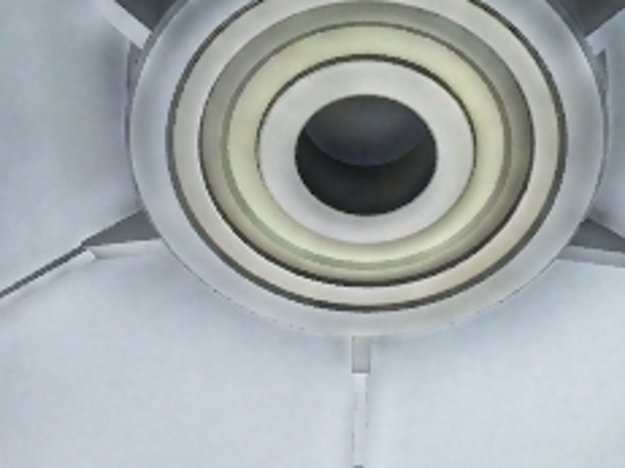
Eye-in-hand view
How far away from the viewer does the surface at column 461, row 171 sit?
99 millimeters
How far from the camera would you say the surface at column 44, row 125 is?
107 millimeters
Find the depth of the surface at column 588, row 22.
94 millimeters
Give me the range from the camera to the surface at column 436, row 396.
125 millimeters
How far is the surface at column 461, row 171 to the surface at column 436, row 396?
35 millimeters
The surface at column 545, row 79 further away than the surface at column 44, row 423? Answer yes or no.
no
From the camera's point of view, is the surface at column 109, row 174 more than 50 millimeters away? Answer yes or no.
yes
